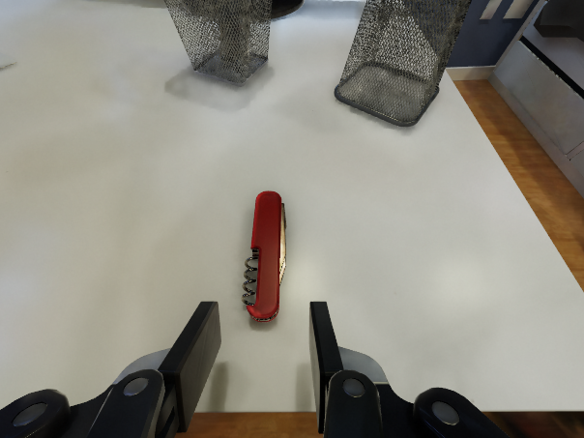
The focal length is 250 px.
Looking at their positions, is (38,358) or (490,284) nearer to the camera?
(38,358)

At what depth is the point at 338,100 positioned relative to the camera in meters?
0.273

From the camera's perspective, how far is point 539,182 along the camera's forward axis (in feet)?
3.985

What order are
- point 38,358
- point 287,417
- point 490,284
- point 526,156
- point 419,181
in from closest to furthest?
point 38,358, point 490,284, point 419,181, point 287,417, point 526,156

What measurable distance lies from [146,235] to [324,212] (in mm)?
135

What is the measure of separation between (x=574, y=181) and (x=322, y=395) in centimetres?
177.9

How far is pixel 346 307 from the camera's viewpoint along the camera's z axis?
0.158m

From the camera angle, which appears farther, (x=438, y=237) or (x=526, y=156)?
(x=526, y=156)

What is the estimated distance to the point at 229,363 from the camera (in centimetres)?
14.0

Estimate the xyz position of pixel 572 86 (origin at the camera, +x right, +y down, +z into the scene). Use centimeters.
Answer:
(136.9, -64.8, 121.7)

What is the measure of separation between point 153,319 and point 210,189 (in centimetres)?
10.3

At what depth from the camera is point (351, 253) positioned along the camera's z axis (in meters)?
0.178

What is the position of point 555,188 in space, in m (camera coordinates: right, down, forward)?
(1.266, -0.150, 1.198)

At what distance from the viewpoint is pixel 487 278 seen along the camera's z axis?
17.1cm

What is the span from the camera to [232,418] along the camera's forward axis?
0.699m

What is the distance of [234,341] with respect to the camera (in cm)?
14.6

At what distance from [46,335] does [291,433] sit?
2.523ft
